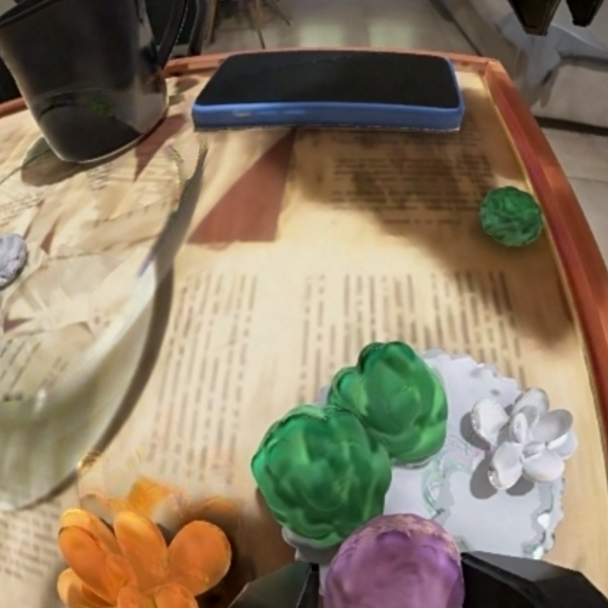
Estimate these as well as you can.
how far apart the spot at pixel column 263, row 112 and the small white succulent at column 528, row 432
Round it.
17 centimetres.

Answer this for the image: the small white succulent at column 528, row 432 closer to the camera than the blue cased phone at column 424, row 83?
Yes.

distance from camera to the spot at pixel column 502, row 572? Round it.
4 centimetres.

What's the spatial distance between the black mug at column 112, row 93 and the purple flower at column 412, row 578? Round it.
21 centimetres.

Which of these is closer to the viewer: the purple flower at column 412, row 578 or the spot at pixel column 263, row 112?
The purple flower at column 412, row 578.

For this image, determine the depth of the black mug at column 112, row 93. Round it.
16 centimetres.

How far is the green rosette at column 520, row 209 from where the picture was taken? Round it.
13 centimetres.

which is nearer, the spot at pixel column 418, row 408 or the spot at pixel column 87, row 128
The spot at pixel column 418, row 408.

